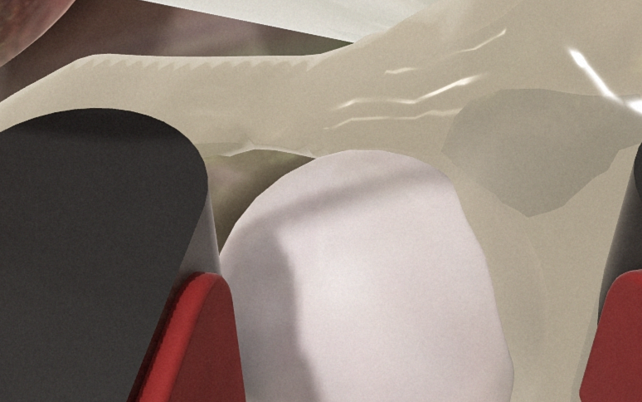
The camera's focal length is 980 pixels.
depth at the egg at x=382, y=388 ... 11.1 cm
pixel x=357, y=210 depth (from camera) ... 11.5 cm
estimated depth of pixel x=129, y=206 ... 9.1 cm
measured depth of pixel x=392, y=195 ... 11.7 cm
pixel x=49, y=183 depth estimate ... 9.3 cm
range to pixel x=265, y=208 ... 12.3 cm
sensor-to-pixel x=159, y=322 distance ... 8.1 cm
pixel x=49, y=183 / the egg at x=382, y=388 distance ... 4.4 cm
